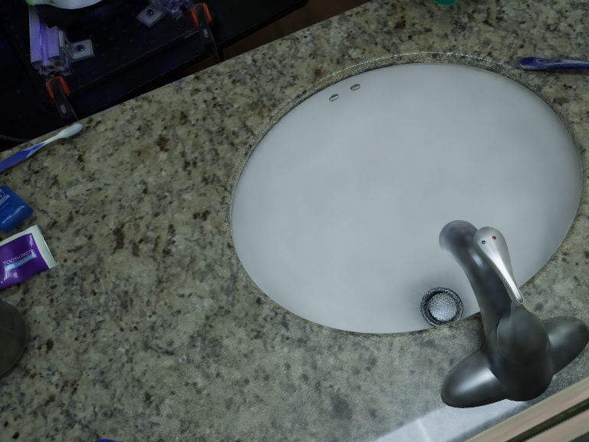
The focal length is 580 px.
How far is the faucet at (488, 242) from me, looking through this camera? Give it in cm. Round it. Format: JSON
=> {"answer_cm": 49}
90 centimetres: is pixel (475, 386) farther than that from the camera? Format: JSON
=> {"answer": false}
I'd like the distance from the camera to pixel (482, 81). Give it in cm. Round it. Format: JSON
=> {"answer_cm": 75}
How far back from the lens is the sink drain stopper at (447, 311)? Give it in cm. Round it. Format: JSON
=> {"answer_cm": 74}
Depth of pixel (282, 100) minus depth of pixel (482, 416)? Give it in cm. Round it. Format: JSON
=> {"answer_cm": 19}
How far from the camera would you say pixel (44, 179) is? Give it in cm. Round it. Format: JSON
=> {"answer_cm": 73}
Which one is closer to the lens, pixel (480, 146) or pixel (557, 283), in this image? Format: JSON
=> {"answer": "pixel (557, 283)"}
